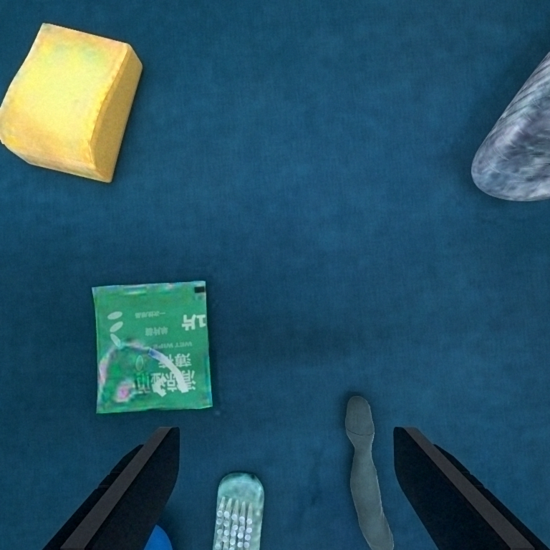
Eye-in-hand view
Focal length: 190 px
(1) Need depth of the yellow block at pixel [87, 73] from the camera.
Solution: 5.6 inches.
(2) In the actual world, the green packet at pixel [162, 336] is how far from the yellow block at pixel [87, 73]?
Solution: 7.9 inches.
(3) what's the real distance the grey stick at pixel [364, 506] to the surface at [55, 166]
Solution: 13.5 inches.
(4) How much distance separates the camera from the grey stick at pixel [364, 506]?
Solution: 5.4 inches.
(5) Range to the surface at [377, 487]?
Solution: 5.4 inches.
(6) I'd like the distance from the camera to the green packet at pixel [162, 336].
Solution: 5.9 inches.
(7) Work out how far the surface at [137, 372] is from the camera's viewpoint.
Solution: 5.9 inches.
